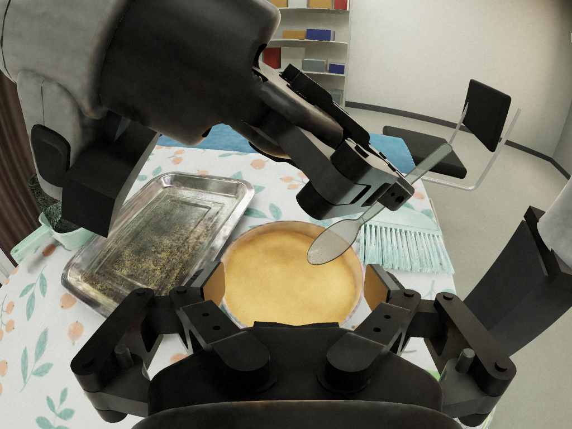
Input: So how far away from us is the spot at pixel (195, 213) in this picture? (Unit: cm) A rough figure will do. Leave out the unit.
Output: 33
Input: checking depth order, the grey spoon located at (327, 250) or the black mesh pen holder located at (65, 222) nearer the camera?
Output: grey spoon
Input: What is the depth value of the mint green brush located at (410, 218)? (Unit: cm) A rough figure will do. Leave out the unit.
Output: 31
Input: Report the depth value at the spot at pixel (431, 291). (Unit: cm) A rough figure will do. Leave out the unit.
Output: 23
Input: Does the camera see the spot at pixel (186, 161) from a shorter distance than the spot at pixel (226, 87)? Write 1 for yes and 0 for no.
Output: 0
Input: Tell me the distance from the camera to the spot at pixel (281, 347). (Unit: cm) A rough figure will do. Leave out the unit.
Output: 7
